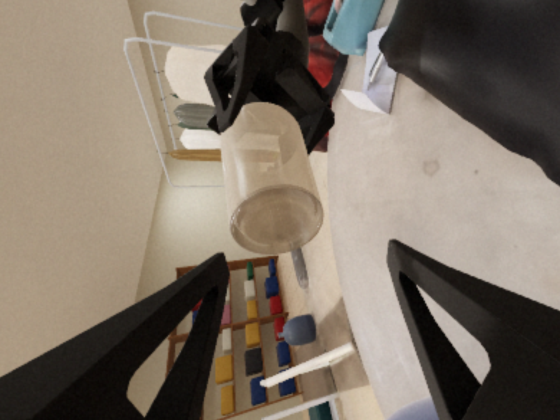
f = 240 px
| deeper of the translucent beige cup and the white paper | the white paper |
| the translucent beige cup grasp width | 51 mm |
